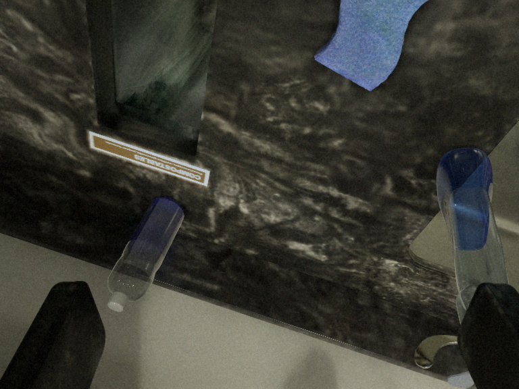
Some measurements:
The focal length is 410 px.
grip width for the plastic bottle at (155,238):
6 cm
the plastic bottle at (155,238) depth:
60 cm
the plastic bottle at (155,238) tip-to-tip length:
16 cm
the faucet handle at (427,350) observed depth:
63 cm
